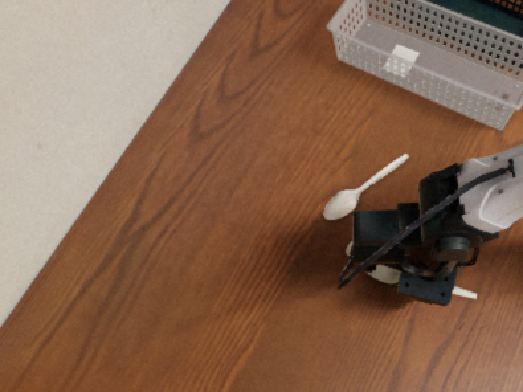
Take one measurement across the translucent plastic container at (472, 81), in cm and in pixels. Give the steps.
Physical size ≈ 14.4 cm
Edge pixels: (416, 93), (450, 10)
Apparent size = √((450 − 416)² + (93 − 10)²) = 90 px
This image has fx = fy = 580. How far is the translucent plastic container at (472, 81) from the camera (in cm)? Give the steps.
Distance = focal length × physical size ÷ apparent size = 580 × 14.4 ÷ 90 = 92.8 cm
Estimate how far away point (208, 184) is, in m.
0.933
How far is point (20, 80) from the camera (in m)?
0.714
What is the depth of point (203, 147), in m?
0.965
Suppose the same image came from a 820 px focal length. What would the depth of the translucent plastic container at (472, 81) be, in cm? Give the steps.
Distance = focal length × physical size ÷ apparent size = 820 × 14.4 ÷ 90 = 131.2 cm
